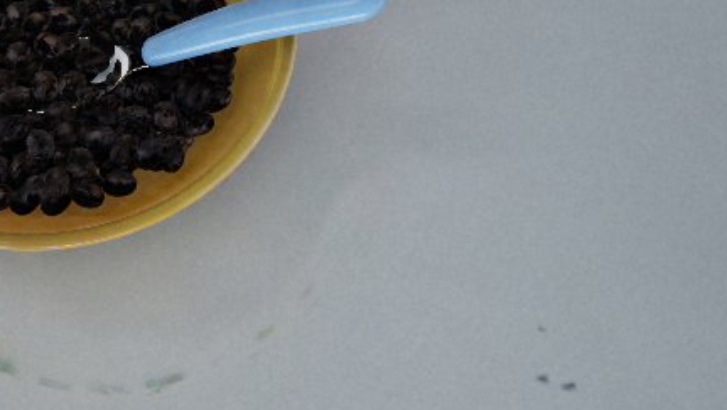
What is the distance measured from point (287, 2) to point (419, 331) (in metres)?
0.11

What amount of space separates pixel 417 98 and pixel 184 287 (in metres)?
0.11

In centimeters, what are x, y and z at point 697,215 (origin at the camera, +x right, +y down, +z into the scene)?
(11.8, 0.4, 36.1)

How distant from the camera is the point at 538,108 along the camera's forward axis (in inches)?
14.73

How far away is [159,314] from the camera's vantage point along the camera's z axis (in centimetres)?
32.8

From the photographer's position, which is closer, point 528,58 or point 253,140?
point 253,140

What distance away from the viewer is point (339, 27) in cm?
38.2

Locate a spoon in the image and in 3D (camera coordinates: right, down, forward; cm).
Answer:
(218,32), at (-4.5, -5.4, 31.4)

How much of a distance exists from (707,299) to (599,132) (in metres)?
0.07

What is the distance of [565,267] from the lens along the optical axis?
34.8 cm

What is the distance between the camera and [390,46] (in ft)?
1.25

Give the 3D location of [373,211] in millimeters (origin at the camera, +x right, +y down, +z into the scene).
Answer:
(3, 2, 350)

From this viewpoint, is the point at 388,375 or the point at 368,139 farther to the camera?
the point at 368,139

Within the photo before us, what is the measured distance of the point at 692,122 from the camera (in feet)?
1.24

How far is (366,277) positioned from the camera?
13.38 inches

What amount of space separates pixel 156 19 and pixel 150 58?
2.5 centimetres

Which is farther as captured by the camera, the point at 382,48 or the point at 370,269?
the point at 382,48

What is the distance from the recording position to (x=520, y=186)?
360mm
